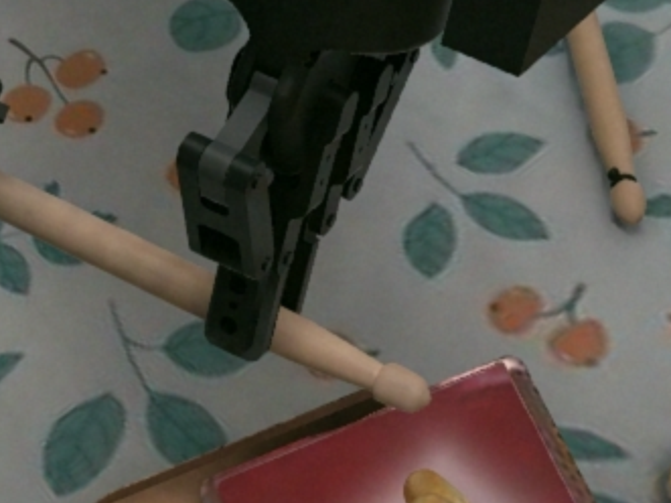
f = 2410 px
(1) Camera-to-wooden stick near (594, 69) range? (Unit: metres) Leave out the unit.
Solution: 1.046
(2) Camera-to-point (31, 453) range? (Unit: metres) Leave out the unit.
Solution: 0.962
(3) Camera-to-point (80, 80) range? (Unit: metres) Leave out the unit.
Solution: 1.063
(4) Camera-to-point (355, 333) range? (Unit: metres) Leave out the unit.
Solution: 0.992
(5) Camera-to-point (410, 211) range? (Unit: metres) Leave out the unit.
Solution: 1.025
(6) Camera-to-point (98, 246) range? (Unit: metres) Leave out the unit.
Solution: 0.821
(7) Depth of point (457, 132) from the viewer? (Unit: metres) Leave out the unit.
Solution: 1.047
